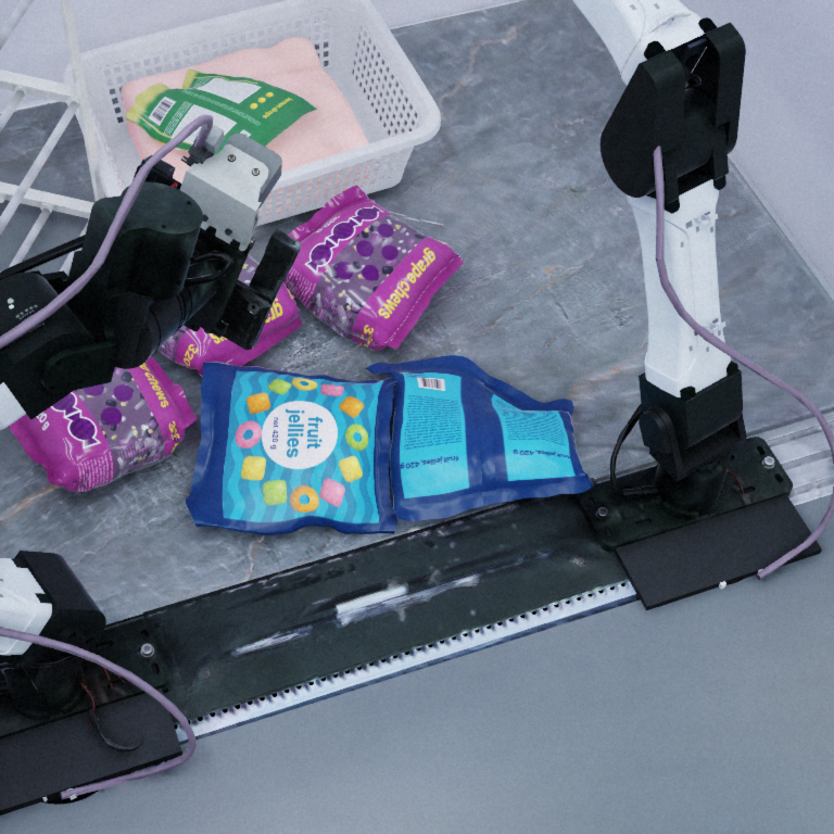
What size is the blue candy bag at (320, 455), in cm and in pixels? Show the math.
Real size ≈ 17.8 cm
Edge pixels: (199, 444), (388, 462)
Size in the image = √((388 − 199)² + (462 − 444)²) = 190 px
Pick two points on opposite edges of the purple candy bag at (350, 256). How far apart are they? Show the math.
Real size ≈ 15.6 cm
Edge pixels: (306, 222), (422, 312)
Size in the image = √((422 − 306)² + (312 − 222)²) = 147 px
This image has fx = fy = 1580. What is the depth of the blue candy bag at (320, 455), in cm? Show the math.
Depth = focal length × real size ÷ size in the image = 1580 × 17.8 ÷ 190 = 148.0 cm
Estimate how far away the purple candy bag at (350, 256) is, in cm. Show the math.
Depth = focal length × real size ÷ size in the image = 1580 × 15.6 ÷ 147 = 167.7 cm
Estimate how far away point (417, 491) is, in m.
1.469
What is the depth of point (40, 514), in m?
1.478
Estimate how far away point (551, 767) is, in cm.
133.0
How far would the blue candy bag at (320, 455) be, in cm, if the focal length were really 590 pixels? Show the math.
Depth = focal length × real size ÷ size in the image = 590 × 17.8 ÷ 190 = 55.3 cm
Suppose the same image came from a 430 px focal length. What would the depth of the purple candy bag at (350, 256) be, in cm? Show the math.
Depth = focal length × real size ÷ size in the image = 430 × 15.6 ÷ 147 = 45.6 cm
